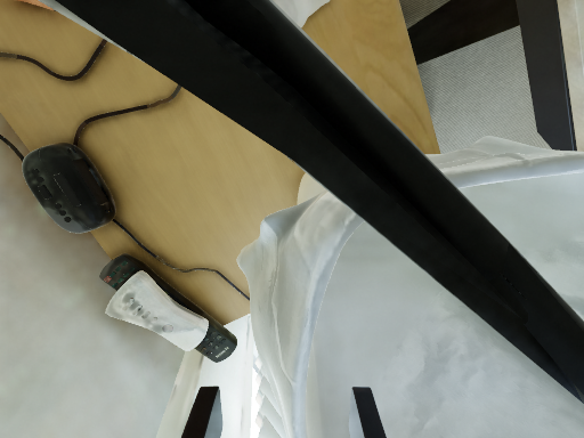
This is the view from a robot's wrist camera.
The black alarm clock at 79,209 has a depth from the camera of 13 inches.
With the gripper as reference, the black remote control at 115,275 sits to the left.
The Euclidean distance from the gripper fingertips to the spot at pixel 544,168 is 5 inches.
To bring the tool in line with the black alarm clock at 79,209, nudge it left.
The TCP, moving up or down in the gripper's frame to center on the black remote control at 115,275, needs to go 3 inches down.
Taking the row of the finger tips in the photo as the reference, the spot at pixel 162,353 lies above it.
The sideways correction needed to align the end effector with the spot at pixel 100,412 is 8 inches to the left.
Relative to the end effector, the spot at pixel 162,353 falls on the left.
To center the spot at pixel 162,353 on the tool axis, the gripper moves 8 inches to the left and 10 inches down.
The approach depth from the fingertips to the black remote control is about 10 inches.
